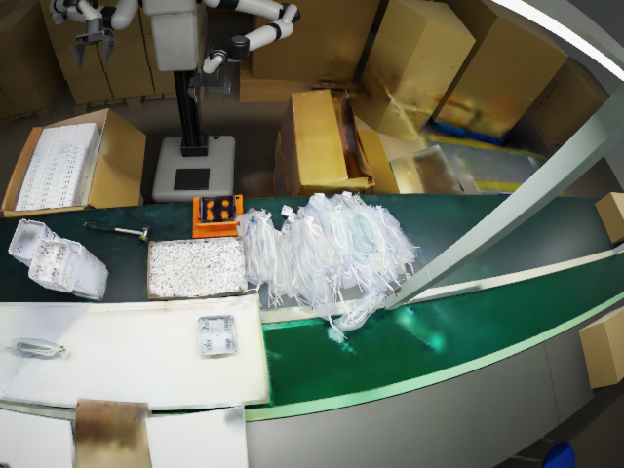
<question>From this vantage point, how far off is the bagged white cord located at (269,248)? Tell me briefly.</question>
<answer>Somewhere near 88.7 cm.</answer>
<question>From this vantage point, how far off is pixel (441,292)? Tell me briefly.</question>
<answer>Somewhere near 103.8 cm.</answer>
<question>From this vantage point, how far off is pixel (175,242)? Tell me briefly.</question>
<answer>Somewhere near 93.3 cm.</answer>
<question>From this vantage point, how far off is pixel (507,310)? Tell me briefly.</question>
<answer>Somewhere near 107.4 cm.</answer>
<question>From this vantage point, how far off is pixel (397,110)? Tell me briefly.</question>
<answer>Somewhere near 220.7 cm.</answer>
